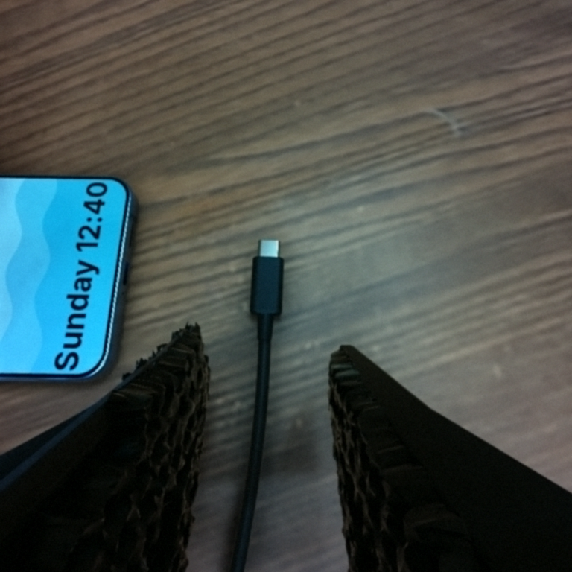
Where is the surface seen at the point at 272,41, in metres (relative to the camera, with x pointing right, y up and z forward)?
(-0.006, 0.113, 0.171)

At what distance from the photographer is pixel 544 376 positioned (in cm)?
12.9

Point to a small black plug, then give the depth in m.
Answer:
[270, 261], 0.133 m

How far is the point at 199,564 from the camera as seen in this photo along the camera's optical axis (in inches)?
4.46

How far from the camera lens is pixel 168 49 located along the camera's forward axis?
6.69 inches

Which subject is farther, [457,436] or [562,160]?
[562,160]

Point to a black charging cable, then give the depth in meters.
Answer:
(250, 503), 0.112 meters

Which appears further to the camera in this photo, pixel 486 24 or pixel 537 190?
pixel 486 24

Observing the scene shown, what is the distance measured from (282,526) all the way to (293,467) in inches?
0.67

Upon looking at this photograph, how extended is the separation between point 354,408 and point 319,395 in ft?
0.251

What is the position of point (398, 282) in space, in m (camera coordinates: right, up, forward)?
(0.042, 0.001, 0.139)

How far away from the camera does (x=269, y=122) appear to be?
159 mm

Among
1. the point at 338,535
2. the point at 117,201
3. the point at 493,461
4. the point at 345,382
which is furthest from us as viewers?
the point at 117,201

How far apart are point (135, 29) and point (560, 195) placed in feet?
0.655

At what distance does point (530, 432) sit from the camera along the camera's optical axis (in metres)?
0.124

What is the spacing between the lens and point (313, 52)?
0.170m

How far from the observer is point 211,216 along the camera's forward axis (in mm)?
146

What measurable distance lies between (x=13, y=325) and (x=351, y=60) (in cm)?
17.3

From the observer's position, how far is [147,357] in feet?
0.429
